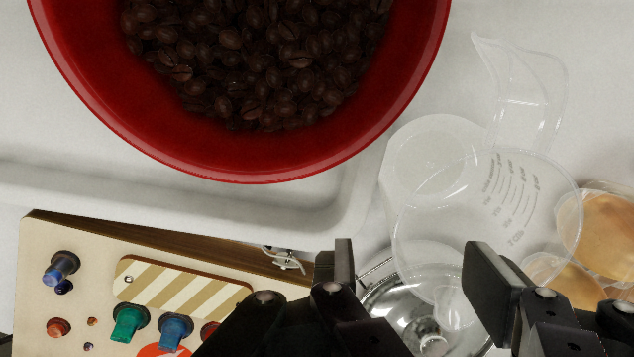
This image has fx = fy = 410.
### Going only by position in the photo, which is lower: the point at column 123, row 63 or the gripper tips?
the gripper tips

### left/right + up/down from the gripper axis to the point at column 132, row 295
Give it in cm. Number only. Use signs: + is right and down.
[-15.0, 5.7]

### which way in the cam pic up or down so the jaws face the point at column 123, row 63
up

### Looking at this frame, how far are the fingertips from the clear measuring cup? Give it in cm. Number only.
11.5

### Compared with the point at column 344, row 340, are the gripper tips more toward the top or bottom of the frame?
top

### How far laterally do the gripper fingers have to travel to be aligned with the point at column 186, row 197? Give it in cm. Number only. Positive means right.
-11.5

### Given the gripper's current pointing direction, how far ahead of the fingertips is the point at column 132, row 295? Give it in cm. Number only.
6.5

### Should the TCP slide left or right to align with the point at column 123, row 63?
left

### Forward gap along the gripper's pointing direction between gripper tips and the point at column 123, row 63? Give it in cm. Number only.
3.9

